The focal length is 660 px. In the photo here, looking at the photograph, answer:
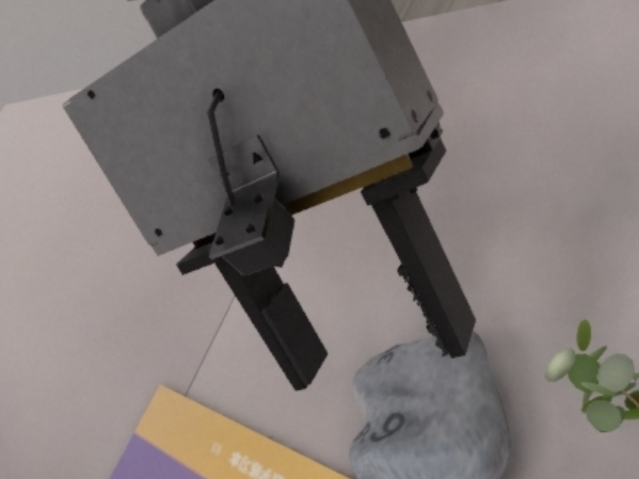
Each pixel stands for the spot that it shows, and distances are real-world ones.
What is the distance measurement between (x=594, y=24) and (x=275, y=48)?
0.994 feet

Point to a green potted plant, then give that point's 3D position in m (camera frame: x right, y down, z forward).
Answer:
(571, 364), at (0.089, 0.044, 0.242)

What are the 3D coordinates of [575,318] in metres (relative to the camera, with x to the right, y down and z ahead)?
(0.133, 0.041, 0.356)

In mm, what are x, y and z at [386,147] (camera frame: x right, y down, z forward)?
(25, -34, 249)

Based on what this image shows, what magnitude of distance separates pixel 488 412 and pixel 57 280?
577mm

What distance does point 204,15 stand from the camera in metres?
0.250

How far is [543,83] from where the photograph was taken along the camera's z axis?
45.9cm

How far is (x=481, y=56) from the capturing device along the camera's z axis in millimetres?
513

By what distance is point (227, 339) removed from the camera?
51.3 cm

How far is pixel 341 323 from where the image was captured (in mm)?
452

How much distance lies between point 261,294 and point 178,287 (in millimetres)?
289

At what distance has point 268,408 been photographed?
45.0 centimetres

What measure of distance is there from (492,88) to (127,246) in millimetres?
403

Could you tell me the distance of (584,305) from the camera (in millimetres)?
357

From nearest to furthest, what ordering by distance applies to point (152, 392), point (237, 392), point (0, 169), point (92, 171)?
point (237, 392), point (152, 392), point (92, 171), point (0, 169)

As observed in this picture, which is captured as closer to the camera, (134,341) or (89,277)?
(134,341)

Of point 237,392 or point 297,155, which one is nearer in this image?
point 297,155

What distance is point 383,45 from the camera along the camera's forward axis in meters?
0.244
